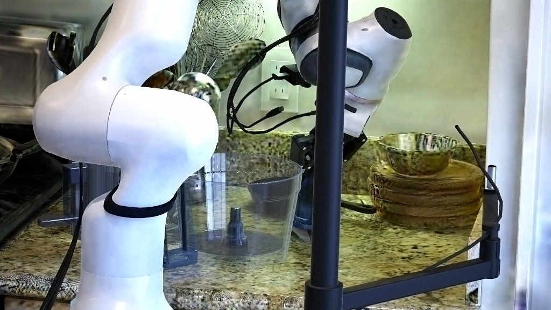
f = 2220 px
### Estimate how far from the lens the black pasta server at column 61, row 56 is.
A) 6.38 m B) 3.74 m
B)

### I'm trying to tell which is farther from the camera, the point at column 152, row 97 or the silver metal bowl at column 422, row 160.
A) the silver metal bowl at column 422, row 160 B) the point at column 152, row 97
A)

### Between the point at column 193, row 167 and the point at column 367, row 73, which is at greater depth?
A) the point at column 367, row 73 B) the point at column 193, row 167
A)

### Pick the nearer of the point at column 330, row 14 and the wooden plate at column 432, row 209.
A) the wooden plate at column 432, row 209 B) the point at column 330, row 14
B)

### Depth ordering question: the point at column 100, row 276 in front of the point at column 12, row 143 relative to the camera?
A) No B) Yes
B)

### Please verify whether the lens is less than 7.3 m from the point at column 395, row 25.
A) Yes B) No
A)

